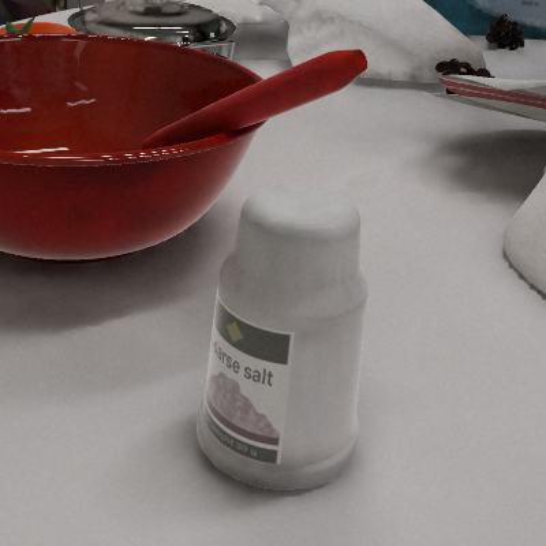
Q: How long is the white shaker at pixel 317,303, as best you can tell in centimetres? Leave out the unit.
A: 7.8
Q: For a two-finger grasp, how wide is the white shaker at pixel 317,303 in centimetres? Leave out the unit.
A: 3.8
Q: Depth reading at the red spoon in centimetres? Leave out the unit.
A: 26.3
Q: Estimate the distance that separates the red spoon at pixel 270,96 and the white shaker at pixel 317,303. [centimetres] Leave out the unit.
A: 9.7
